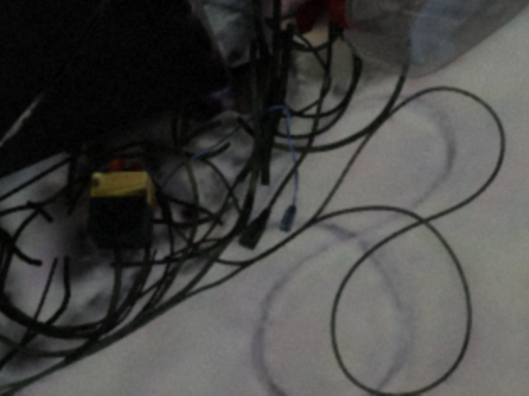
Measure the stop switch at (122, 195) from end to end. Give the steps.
Physical size ≈ 10.6 cm
Edges: (118, 247), (125, 158)
Size in pixels = √((125 − 118)² + (247 − 158)²) = 89 px
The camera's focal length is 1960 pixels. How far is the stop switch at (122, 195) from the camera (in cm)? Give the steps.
Distance = focal length × physical size ÷ size in pixels = 1960 × 10.6 ÷ 89 = 233.4 cm
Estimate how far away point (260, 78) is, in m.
2.395
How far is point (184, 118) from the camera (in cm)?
238.9
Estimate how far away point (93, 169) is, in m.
2.392
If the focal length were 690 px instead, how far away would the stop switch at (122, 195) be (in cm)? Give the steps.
Distance = focal length × physical size ÷ size in pixels = 690 × 10.6 ÷ 89 = 82.2 cm
